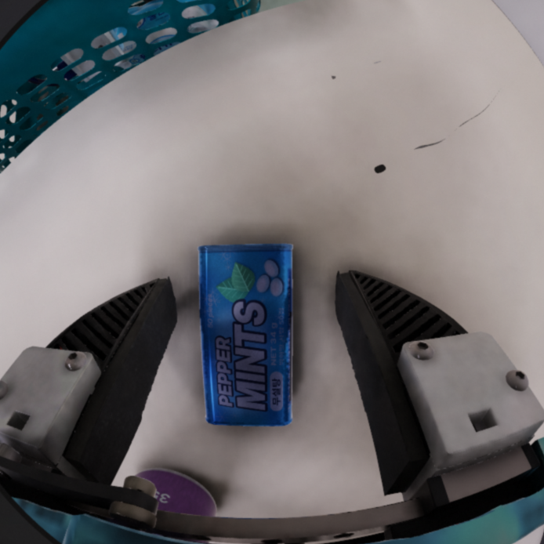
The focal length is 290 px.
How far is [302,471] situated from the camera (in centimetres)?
13.9

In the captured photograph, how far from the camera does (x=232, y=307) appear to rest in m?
0.114

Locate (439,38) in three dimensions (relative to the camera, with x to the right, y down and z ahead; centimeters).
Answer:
(11.5, -16.1, 13.3)

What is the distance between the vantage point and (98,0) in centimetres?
9.4

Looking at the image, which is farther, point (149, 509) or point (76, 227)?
point (76, 227)

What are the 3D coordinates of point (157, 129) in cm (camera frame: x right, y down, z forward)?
(-6.1, -7.6, 13.6)

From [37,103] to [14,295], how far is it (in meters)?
0.149

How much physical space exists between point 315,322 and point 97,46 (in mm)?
283

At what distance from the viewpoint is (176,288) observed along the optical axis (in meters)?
0.138

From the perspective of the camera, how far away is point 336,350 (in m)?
0.137

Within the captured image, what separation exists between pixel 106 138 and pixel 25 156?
0.233 ft

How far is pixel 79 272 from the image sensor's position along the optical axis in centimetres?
13.8

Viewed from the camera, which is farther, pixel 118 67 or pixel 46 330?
pixel 118 67

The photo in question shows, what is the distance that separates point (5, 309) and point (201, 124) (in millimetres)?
176

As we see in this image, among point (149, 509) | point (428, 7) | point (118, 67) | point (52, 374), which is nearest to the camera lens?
point (149, 509)

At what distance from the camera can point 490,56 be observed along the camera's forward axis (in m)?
0.133

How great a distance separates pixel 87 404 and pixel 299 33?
203 millimetres

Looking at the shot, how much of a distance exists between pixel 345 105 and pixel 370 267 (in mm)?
86

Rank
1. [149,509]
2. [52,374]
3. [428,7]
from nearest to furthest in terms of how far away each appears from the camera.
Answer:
[149,509], [52,374], [428,7]

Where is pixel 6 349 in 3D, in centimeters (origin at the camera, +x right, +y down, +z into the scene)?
(-18.4, 5.3, 14.0)

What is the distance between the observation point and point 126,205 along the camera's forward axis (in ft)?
0.450

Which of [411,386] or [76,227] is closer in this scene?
[411,386]

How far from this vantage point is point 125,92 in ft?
0.446
